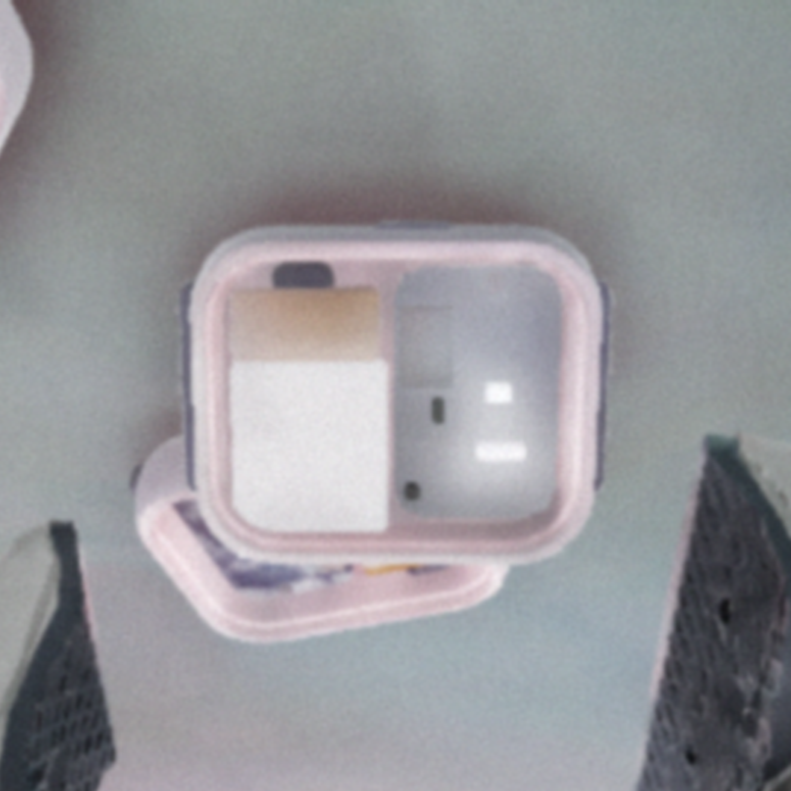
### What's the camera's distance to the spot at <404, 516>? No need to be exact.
Roughly 15 centimetres

